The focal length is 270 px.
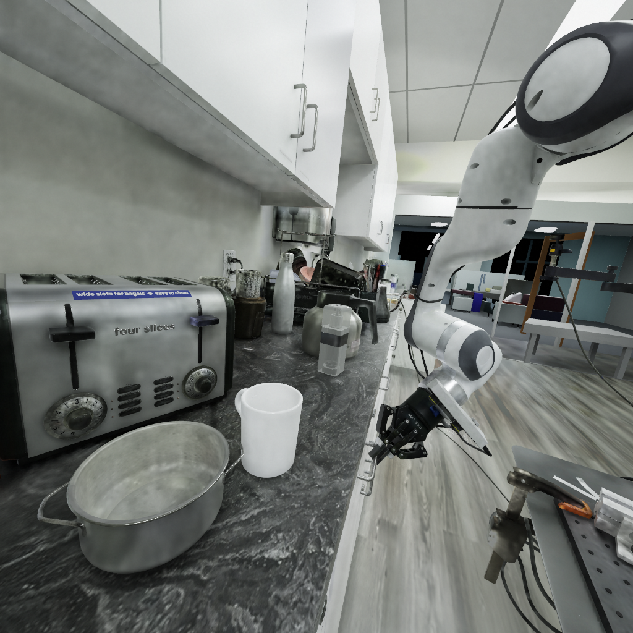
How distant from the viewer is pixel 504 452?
5.812 feet

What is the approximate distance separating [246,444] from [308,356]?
408mm

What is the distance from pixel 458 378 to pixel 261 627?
50.2 cm

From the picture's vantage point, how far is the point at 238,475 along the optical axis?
0.303 m

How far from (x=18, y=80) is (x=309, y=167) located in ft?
1.860

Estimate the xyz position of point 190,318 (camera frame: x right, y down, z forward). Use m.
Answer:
(-0.175, 0.003, 0.373)

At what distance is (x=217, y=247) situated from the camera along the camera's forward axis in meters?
0.925

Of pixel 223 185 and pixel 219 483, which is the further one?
pixel 223 185

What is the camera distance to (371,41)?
3.882 ft

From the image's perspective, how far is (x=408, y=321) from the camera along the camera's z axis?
1.984 feet

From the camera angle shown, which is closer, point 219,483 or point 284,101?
point 219,483

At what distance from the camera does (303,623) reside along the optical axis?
185mm

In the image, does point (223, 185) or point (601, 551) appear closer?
point (601, 551)

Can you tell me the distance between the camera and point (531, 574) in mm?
1048

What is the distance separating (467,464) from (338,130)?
74.28 inches

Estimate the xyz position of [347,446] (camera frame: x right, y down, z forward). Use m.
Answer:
(0.042, 0.179, 0.369)

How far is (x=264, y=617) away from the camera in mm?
186
